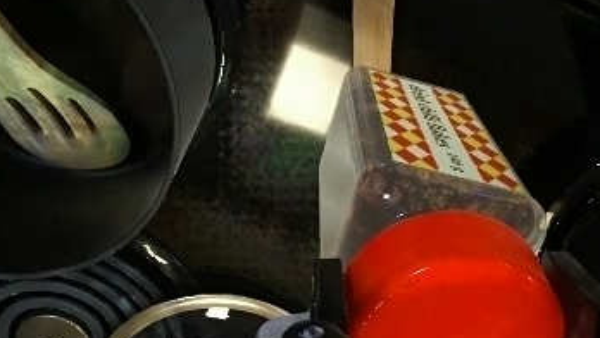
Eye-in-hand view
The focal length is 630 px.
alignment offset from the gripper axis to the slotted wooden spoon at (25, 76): Left: 178 millimeters, then up: 37 millimeters
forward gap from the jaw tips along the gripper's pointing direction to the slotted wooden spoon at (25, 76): 179 millimeters
